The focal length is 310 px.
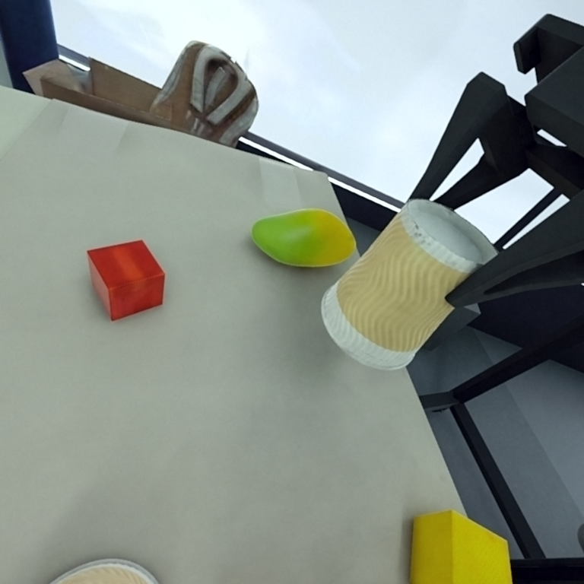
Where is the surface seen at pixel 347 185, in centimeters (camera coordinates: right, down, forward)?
(23.5, -44.9, 130.6)

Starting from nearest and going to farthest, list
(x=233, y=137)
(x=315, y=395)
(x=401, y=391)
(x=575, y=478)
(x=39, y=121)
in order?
(x=315, y=395), (x=401, y=391), (x=39, y=121), (x=233, y=137), (x=575, y=478)

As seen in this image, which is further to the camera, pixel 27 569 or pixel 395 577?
pixel 395 577

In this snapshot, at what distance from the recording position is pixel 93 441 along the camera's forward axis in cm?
18.3

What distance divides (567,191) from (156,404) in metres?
0.268

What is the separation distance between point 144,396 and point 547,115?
261 mm

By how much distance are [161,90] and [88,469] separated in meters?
1.221

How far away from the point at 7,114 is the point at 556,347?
125.9 cm

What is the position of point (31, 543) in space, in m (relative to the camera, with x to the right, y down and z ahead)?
(-0.125, 0.121, 0.149)

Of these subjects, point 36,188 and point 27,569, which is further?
point 36,188

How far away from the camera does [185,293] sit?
272mm

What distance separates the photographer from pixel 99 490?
170mm

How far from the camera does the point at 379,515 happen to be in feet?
0.695

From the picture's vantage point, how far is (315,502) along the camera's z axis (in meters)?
0.203

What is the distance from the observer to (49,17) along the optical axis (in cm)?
92.4

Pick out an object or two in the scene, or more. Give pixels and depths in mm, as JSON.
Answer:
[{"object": "yellow green mango", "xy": [290, 234], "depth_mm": 309}, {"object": "red block", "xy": [112, 277], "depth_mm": 213}, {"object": "paper cup", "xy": [387, 295], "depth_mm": 162}]

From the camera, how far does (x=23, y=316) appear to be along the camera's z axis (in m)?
0.213

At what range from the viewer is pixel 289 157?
4.155 ft
